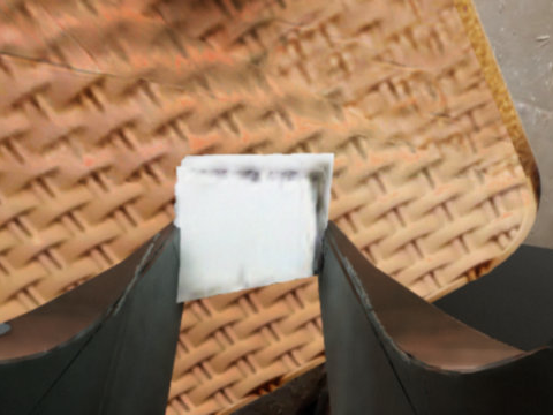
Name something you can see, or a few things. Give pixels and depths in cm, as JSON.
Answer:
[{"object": "white block", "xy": [241, 221], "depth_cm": 13.4}]

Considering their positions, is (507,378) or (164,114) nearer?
(507,378)

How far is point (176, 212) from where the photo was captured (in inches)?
5.36

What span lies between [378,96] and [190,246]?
4.13 inches

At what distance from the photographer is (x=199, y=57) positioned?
194mm

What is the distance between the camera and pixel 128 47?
0.625 feet

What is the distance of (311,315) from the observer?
0.24m

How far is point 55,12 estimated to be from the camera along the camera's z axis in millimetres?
183

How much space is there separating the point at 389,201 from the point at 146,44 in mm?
110

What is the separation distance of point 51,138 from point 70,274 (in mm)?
56

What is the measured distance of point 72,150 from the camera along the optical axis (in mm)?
203

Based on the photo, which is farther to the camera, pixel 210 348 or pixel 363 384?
pixel 210 348

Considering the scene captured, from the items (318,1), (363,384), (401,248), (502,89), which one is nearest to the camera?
(363,384)

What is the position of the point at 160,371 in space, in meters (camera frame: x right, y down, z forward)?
(-0.025, 0.035, 0.120)

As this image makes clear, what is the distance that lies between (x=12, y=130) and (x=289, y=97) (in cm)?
9.9

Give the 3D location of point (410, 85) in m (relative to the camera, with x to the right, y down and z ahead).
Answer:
(0.049, -0.045, 0.206)

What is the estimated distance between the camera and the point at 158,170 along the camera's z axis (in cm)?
21.0

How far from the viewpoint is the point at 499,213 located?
0.23m
